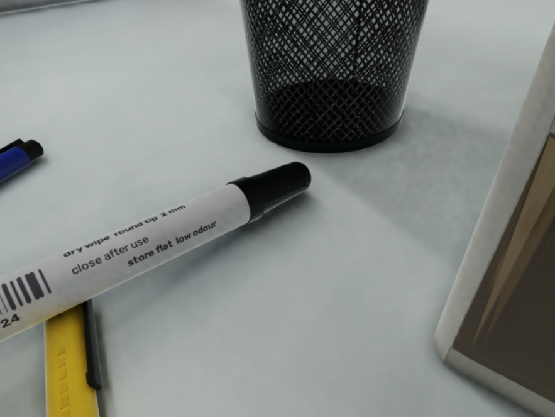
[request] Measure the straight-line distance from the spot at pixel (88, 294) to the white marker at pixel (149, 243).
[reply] 21 mm
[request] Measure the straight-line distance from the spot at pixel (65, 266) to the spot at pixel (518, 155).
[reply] 105 mm
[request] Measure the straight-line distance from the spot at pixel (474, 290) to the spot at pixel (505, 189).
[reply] 25 mm
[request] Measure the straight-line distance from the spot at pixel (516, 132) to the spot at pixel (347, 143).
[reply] 117 mm
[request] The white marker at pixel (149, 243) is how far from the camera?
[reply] 111 mm
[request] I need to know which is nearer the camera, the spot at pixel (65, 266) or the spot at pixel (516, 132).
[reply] the spot at pixel (516, 132)
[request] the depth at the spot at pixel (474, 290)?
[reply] 80 mm
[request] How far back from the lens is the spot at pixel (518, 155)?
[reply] 62 mm
